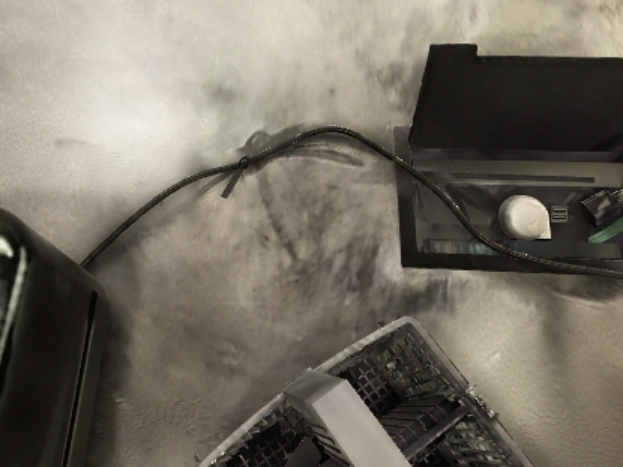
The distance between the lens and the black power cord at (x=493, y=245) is 41.7 cm.
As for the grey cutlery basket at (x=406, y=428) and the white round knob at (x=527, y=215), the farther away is the white round knob.
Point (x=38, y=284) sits 24.8 cm from the camera.
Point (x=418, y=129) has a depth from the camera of 45.4 cm.
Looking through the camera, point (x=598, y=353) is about 41.5 cm away.
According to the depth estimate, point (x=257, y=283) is 40.6 cm from the camera.
